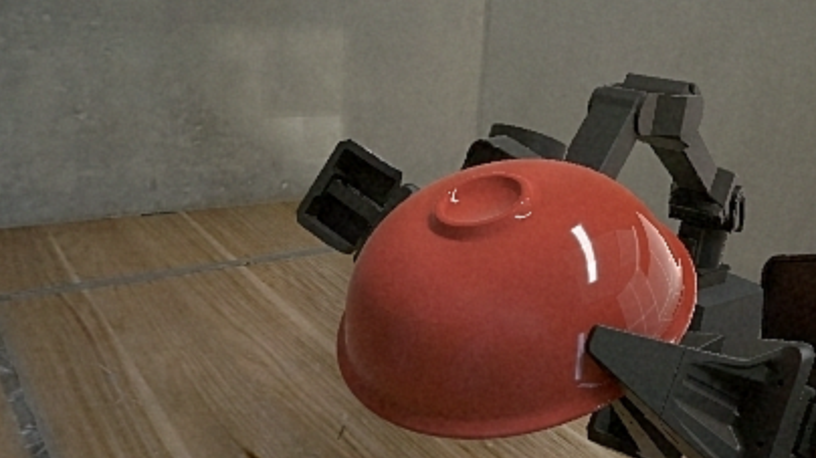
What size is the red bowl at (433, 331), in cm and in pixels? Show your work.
True span ≈ 13.8 cm
Edges: (385, 420), (626, 188)
Apparent span = √((626 - 385)² + (420 - 188)²) = 335 px
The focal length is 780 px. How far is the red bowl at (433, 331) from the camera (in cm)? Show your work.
Depth = focal length · true span / apparent span = 780 · 13.8 / 335 = 32.1 cm
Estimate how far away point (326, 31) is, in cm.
114.7
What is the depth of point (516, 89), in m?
1.382
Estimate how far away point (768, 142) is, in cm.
186.5
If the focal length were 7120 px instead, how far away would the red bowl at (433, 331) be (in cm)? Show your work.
Depth = focal length · true span / apparent span = 7120 · 13.8 / 335 = 293.3 cm
